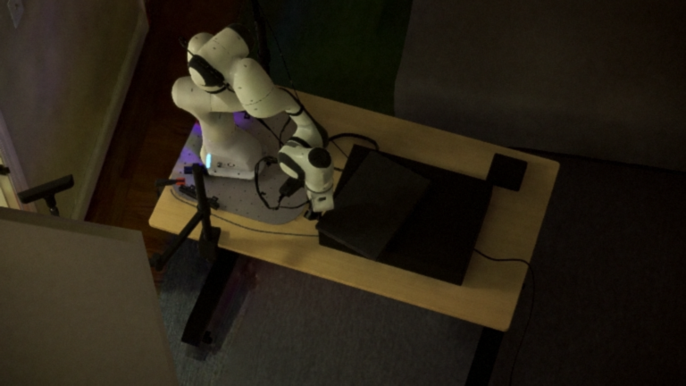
The laptop measures 0.2 m across.
